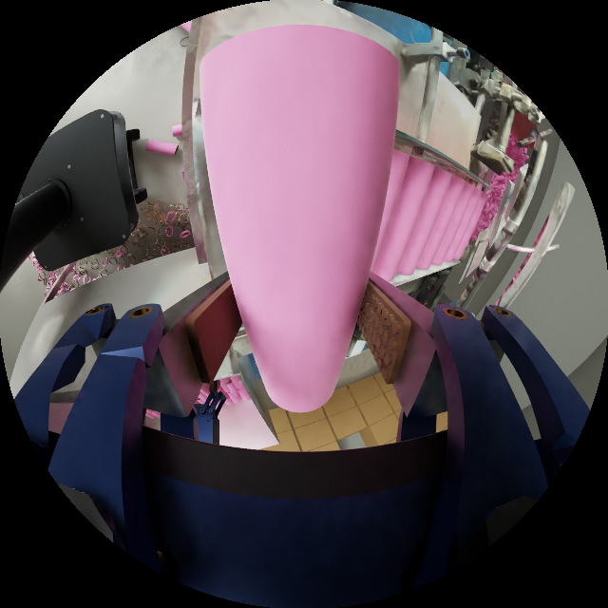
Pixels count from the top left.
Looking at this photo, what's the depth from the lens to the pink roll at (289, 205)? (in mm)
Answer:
around 38 millimeters
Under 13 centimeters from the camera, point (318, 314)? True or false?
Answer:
true
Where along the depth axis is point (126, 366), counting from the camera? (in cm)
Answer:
around 2.0 centimeters
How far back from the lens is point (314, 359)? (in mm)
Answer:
around 80 millimeters
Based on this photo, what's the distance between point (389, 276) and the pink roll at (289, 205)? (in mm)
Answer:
around 263 millimeters
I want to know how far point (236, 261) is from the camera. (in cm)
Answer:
around 5.4 centimeters
